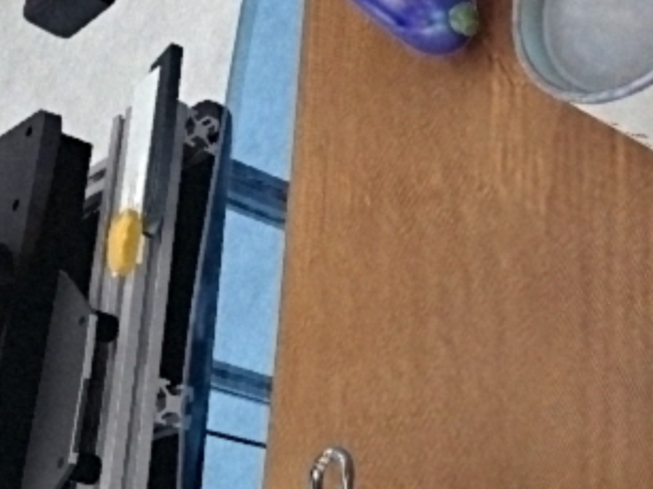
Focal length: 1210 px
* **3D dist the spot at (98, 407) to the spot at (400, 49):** 21.4 cm
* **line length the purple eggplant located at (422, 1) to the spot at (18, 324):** 25.8 cm
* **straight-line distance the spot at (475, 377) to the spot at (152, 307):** 22.8 cm
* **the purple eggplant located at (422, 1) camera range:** 39.3 cm
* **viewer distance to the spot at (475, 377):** 36.4 cm
